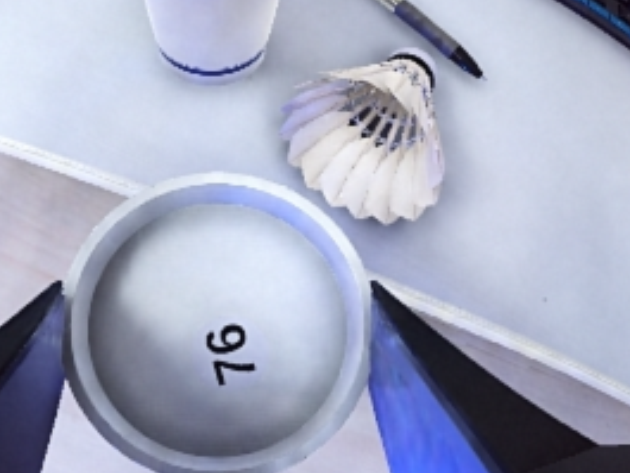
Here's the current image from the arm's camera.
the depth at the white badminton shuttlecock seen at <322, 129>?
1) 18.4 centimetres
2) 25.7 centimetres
1
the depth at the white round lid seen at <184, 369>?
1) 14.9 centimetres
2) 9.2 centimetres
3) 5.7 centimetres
2
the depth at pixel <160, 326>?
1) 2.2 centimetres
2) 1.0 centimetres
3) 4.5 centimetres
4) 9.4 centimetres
4
